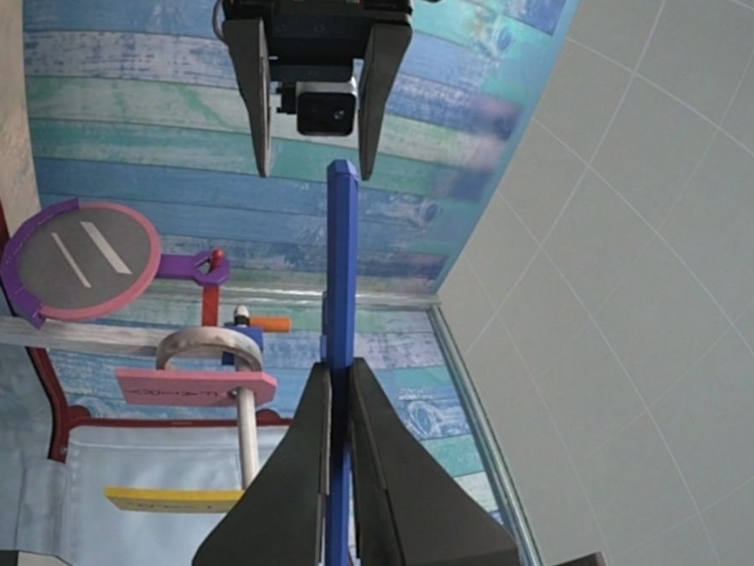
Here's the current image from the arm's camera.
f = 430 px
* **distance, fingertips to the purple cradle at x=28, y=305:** 24.5 cm.
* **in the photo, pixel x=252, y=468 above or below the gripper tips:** Below.
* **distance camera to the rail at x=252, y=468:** 28.7 cm.
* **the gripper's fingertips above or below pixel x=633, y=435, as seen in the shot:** Above.
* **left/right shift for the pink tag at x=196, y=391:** Left: 10.3 cm.
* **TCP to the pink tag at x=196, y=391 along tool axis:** 12.2 cm.
